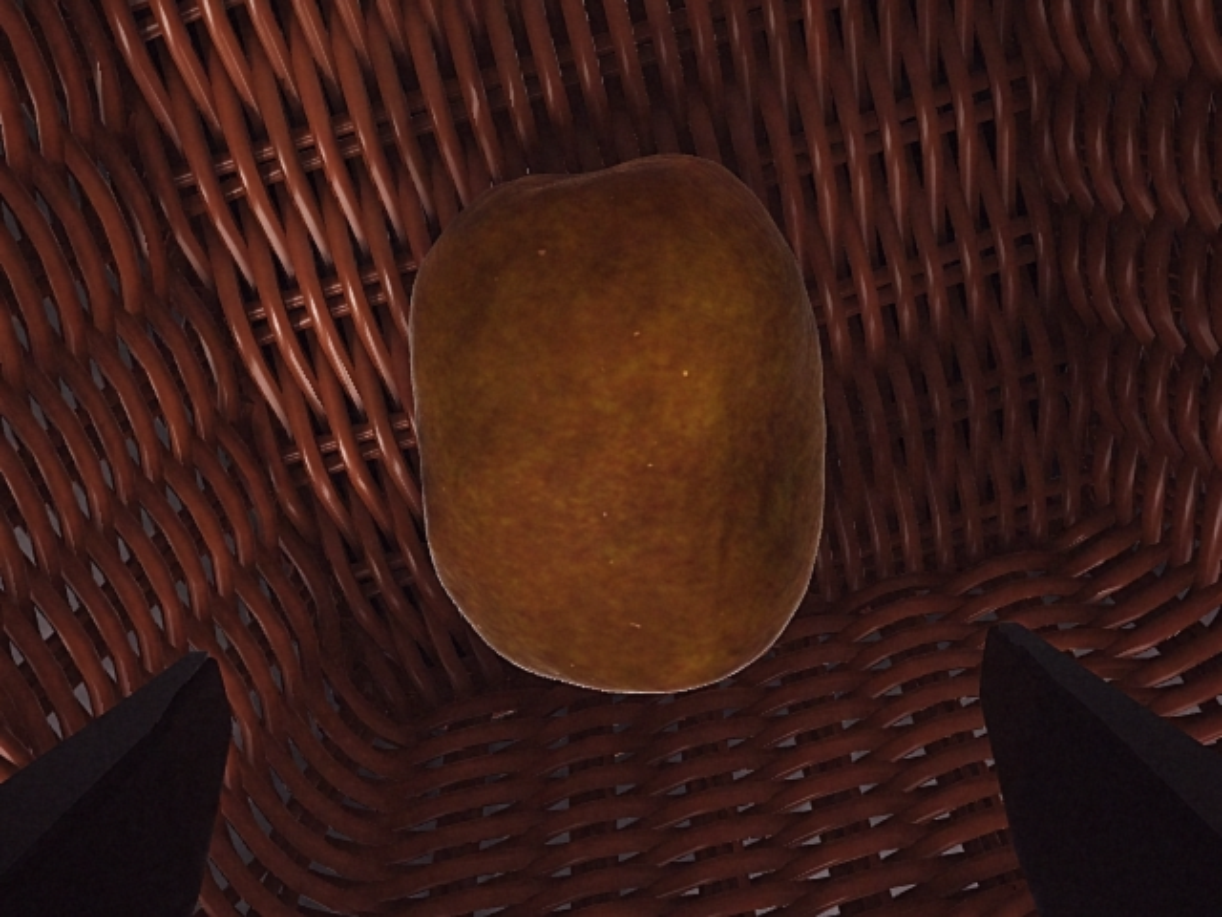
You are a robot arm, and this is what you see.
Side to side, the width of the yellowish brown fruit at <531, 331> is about 53mm.
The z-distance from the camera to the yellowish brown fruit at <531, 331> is 151mm.
